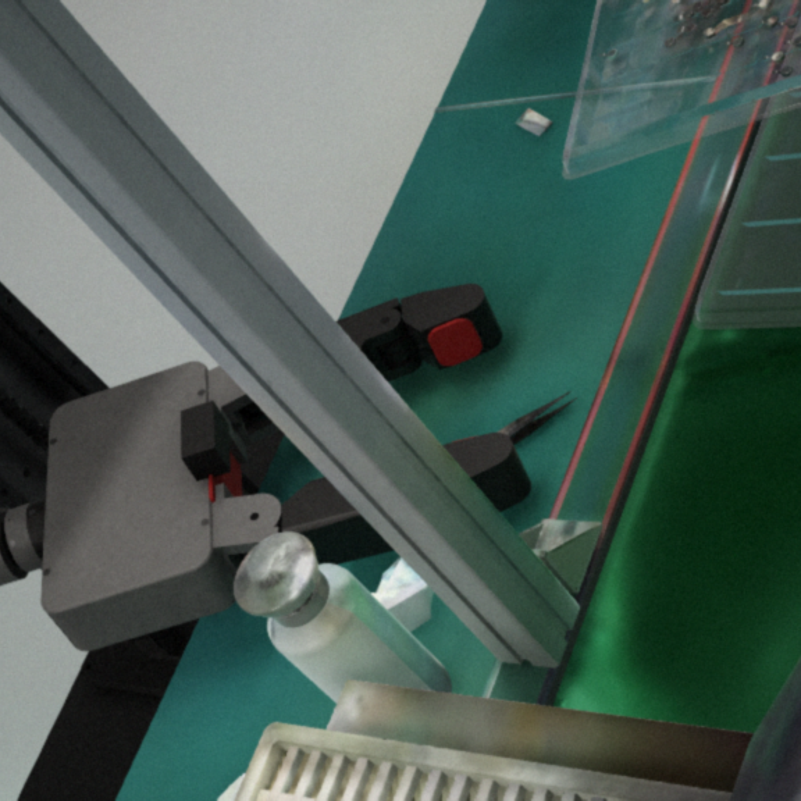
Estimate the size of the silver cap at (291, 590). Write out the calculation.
Actual size ~ 4.9 cm
Endpoints: (251, 550), (316, 615)
Apparent size = sqrt((316 - 251)**2 + (615 - 550)**2) = 92 px
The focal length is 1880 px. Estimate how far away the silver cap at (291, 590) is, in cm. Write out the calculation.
Distance = focal length * actual size / apparent size = 1880 * 4.9 / 92 = 100.1 cm
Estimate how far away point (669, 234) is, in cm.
117.0
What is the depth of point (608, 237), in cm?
121.1
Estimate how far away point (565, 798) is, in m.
0.84
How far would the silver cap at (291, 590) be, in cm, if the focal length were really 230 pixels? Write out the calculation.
Distance = focal length * actual size / apparent size = 230 * 4.9 / 92 = 12.2 cm
